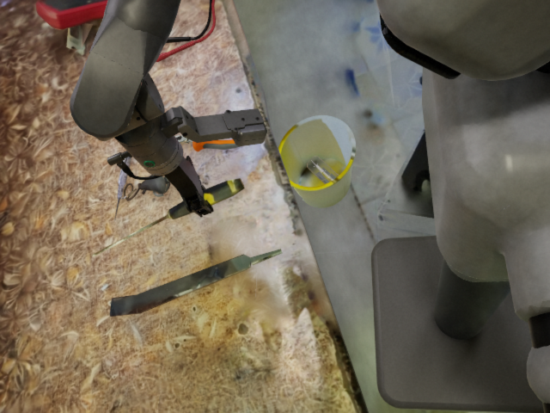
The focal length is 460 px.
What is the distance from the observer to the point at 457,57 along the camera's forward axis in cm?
24.4

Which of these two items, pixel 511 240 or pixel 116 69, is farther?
pixel 116 69

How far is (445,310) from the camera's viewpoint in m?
1.03

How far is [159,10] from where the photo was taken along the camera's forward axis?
457mm

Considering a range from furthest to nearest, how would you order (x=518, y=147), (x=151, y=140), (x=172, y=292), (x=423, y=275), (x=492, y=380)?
1. (x=423, y=275)
2. (x=492, y=380)
3. (x=172, y=292)
4. (x=151, y=140)
5. (x=518, y=147)

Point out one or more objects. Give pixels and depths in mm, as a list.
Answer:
- grey flat file (140,306): 741 mm
- clear container (326,171): 1776 mm

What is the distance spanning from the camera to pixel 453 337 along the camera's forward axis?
1240 millimetres

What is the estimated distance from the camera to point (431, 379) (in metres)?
1.22

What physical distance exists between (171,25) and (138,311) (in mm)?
453

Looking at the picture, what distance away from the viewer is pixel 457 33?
22.5cm

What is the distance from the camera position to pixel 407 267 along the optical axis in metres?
1.35

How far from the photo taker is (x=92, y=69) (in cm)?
44.5

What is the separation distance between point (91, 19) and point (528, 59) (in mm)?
963

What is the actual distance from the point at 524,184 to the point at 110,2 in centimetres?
40.3

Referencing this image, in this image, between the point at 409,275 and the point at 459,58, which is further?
the point at 409,275

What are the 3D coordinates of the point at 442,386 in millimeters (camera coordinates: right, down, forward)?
(436, 470, 1209)

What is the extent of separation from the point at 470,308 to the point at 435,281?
1.411 ft

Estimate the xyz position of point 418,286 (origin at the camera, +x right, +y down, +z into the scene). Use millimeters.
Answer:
(409, 230, 1325)
